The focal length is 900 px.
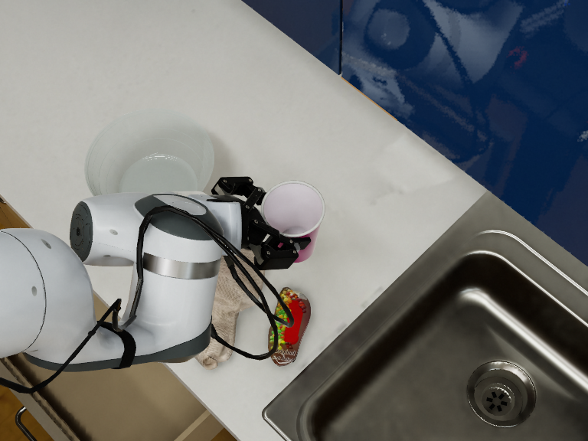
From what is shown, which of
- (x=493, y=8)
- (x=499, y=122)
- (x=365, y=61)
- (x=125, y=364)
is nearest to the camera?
(x=493, y=8)

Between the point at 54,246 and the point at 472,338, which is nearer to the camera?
the point at 54,246

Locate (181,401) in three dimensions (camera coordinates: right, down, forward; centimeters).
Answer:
(-19.1, 30.6, 151.2)

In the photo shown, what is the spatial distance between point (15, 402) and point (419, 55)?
1.78 meters

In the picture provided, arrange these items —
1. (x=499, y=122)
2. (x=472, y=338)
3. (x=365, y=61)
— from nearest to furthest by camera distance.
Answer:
(x=499, y=122)
(x=365, y=61)
(x=472, y=338)

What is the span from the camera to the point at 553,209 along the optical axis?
775mm

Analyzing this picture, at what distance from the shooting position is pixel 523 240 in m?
1.44

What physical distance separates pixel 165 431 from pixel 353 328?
373mm

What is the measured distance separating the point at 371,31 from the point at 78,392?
963 millimetres

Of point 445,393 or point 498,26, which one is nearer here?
point 498,26

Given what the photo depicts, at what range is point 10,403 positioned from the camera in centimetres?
223.8

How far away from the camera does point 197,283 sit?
97.6cm

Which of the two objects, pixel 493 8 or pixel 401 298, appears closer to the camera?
pixel 493 8

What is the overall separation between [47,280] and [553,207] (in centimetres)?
43.8

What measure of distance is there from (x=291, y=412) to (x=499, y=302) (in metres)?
0.42

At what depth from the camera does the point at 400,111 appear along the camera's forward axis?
85.9cm

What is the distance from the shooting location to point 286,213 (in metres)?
1.31

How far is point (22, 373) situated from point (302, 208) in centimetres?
60.9

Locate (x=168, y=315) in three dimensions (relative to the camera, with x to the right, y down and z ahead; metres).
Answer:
(-0.136, 0.103, 0.974)

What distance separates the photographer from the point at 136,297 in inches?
38.15

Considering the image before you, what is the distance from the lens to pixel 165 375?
153.4cm

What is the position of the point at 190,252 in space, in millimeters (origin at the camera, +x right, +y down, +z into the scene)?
(-111, 34, 961)

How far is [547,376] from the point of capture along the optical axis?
1.46 metres
